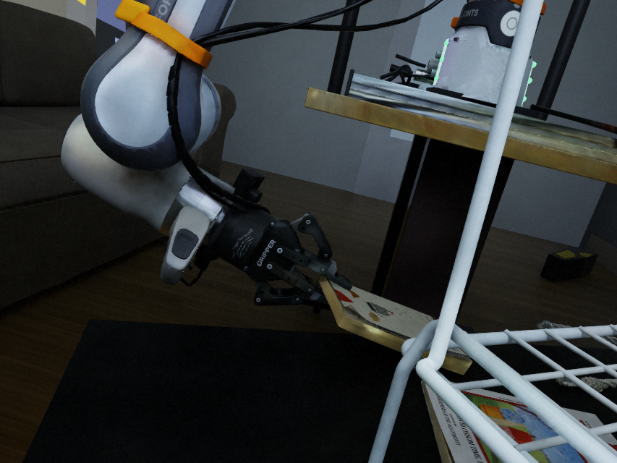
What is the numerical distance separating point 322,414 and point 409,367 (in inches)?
10.20

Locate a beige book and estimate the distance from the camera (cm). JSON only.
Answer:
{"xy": [362, 319], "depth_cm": 45.1}

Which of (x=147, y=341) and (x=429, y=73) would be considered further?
(x=429, y=73)

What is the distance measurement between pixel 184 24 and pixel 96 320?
1.011 ft

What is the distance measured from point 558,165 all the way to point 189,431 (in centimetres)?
59.9

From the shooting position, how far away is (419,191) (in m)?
0.780

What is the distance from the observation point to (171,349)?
16.79 inches

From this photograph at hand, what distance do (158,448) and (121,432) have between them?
0.107ft

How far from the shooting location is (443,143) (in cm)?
75.1

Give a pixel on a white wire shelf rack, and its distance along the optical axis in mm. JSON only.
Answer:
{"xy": [561, 426], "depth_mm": 110}

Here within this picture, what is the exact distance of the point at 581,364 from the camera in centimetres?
58.5

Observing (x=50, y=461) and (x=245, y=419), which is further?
(x=245, y=419)

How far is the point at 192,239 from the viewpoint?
44.1cm

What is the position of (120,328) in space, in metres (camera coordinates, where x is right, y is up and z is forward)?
(-0.197, -0.102, 0.443)

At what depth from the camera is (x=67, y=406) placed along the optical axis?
1.090 ft

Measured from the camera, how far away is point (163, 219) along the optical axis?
0.453 m

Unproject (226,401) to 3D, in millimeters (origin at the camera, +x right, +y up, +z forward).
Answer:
(-73, -151, 375)

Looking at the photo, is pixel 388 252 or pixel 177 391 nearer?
pixel 177 391

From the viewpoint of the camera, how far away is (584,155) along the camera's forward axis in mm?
637
